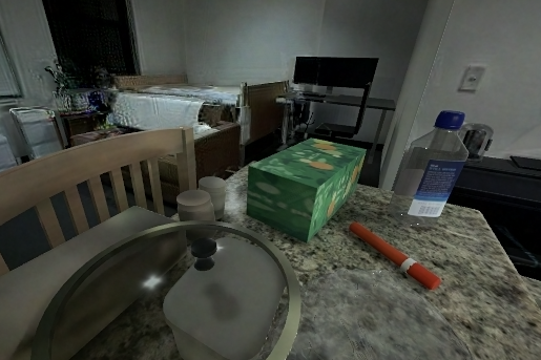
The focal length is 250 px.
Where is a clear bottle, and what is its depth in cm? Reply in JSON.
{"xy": [416, 192], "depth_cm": 38.4}
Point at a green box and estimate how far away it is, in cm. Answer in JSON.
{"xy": [308, 186], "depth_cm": 33.2}
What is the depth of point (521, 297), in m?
0.290
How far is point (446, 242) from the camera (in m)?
0.377
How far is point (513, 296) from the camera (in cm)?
29.1
